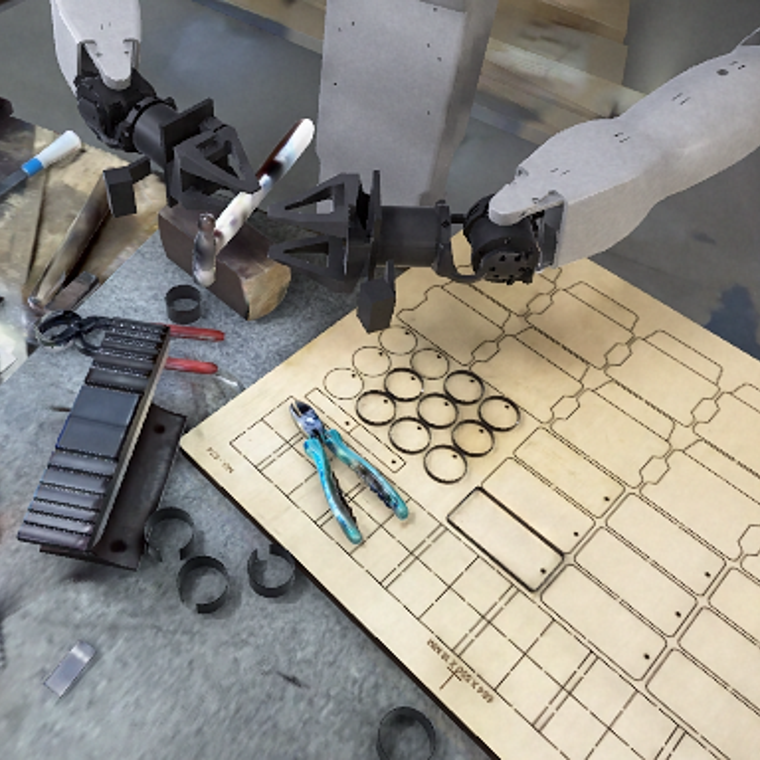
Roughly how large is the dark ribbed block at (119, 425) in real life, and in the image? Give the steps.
Physical size ≈ 23.6 cm
Edges: (75, 559), (154, 322)
Apparent size = √((154 - 75)² + (559 - 322)²) = 250 px
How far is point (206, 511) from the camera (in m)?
0.774
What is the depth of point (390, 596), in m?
0.706
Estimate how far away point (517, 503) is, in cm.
76.8
